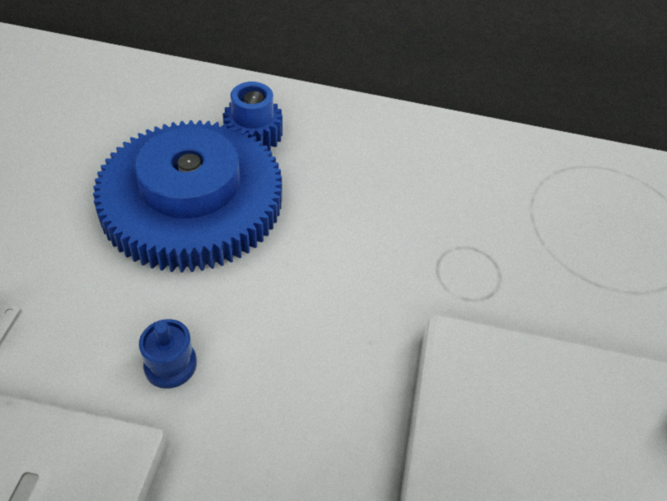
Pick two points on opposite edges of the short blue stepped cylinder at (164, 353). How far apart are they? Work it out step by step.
Real size ≈ 1.4 cm
Endpoints: (142, 358), (193, 348)
Apparent size = √((193 − 142)² + (358 − 348)²) = 52 px
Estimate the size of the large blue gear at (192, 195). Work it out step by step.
Real size ≈ 6.2 cm
Endpoints: (94, 204), (282, 187)
Apparent size = √((282 − 94)² + (204 − 187)²) = 189 px
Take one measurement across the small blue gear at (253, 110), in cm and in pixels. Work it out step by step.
Real size ≈ 2.3 cm
Endpoints: (230, 97), (282, 126)
Apparent size = √((282 − 230)² + (126 − 97)²) = 60 px
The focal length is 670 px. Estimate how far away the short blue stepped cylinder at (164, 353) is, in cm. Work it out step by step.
Depth = focal length × real size ÷ apparent size = 670 × 1.4 ÷ 52 = 18.0 cm
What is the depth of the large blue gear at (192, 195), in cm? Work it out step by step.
Depth = focal length × real size ÷ apparent size = 670 × 6.2 ÷ 189 = 22.0 cm
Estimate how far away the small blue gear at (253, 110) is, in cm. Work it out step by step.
Depth = focal length × real size ÷ apparent size = 670 × 2.3 ÷ 60 = 25.7 cm
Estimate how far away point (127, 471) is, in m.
0.166
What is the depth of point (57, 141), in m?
0.250
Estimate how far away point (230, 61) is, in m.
0.307
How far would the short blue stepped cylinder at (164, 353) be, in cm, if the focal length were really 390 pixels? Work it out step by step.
Depth = focal length × real size ÷ apparent size = 390 × 1.4 ÷ 52 = 10.5 cm
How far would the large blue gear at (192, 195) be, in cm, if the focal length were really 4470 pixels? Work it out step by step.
Depth = focal length × real size ÷ apparent size = 4470 × 6.2 ÷ 189 = 146.6 cm
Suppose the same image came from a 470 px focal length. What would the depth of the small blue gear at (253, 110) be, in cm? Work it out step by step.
Depth = focal length × real size ÷ apparent size = 470 × 2.3 ÷ 60 = 18.0 cm
